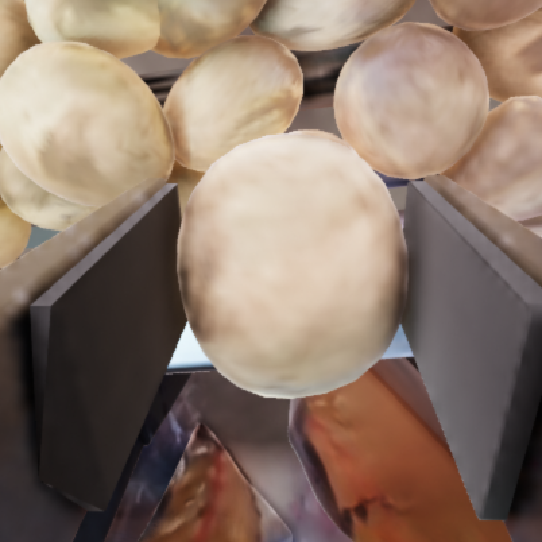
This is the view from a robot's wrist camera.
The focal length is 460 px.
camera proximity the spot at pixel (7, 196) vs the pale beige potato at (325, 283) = pale beige potato at (325, 283)
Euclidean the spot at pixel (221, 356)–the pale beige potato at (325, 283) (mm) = 24
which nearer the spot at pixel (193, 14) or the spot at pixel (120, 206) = spot at pixel (120, 206)
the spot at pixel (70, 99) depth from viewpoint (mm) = 112
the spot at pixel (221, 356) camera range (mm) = 82
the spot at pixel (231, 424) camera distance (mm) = 1247
